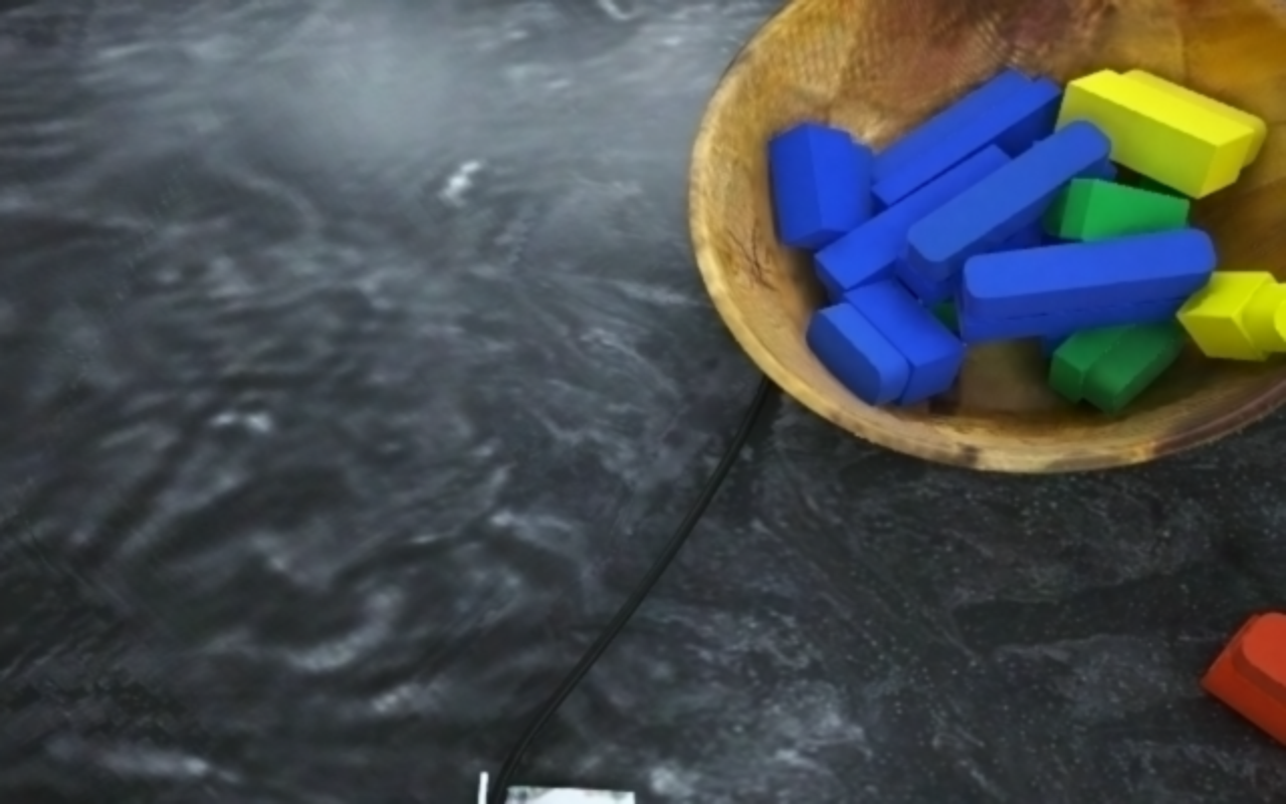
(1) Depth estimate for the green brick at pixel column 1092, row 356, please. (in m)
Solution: 0.663 m
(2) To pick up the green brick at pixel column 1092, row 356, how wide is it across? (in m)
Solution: 0.042 m
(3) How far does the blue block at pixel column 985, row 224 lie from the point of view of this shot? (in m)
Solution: 0.669 m
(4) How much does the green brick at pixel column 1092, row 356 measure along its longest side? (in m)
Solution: 0.059 m
